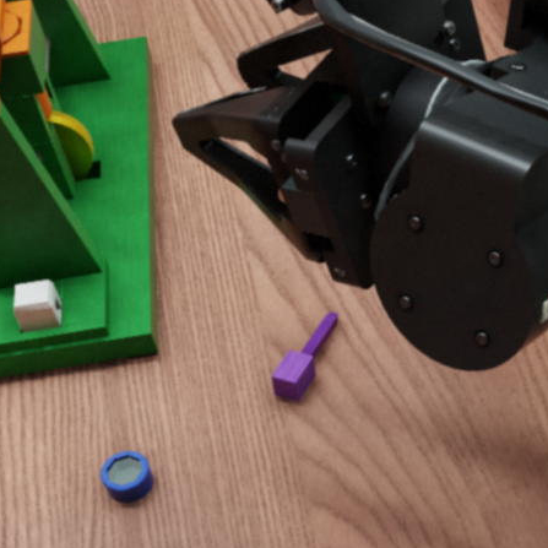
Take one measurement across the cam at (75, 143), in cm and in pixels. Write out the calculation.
Actual span ≈ 3.8 cm
Opposite edges: (61, 112), (89, 171)
Span in pixels = sqrt((89 - 61)^2 + (171 - 112)^2) = 65 px
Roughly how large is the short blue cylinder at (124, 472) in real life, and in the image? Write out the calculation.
Actual span ≈ 2.6 cm
Opposite edges: (115, 453), (139, 500)
Span in pixels = sqrt((139 - 115)^2 + (500 - 453)^2) = 53 px
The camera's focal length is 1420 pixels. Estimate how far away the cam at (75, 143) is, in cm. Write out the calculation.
Distance = focal length * actual span / span in pixels = 1420 * 3.8 / 65 = 83.0 cm
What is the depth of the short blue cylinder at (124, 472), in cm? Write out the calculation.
Distance = focal length * actual span / span in pixels = 1420 * 2.6 / 53 = 69.7 cm
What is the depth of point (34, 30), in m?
0.754
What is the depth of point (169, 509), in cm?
70.2
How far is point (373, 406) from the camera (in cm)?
72.9
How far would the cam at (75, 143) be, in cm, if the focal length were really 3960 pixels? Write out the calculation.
Distance = focal length * actual span / span in pixels = 3960 * 3.8 / 65 = 231.5 cm
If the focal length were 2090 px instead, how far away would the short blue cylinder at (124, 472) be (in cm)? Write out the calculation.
Distance = focal length * actual span / span in pixels = 2090 * 2.6 / 53 = 102.5 cm
